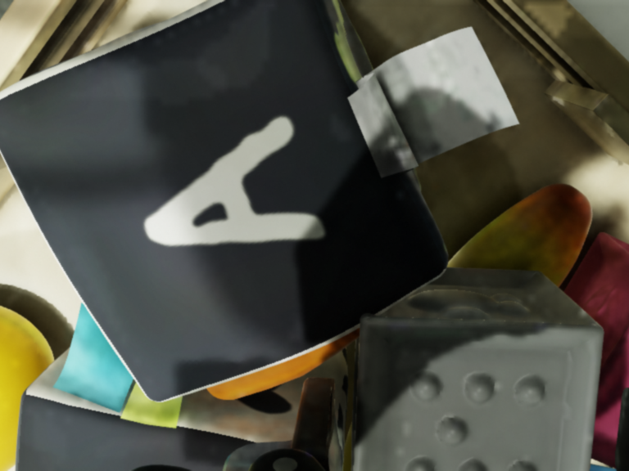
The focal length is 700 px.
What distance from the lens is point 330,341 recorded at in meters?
0.161

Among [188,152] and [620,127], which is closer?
[188,152]

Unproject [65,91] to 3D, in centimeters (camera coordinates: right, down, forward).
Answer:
(-5.0, -2.9, 14.5)

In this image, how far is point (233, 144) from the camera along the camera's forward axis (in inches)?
5.63

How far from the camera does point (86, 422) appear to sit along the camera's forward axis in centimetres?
17.3

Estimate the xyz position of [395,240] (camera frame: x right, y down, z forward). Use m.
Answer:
(0.017, 0.001, 0.151)

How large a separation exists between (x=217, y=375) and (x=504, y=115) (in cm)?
8.6

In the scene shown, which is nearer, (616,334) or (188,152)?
(188,152)

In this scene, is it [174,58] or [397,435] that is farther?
[397,435]

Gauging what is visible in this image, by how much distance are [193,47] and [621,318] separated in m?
0.138

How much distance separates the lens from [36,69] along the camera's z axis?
19.5 centimetres

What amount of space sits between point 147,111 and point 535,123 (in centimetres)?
12.8

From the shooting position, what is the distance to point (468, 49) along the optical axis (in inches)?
4.87

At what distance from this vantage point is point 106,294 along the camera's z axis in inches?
6.18

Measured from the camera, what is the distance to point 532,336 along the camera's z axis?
15.2 cm

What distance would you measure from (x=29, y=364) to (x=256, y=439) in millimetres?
86

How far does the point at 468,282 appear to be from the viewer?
0.198 meters
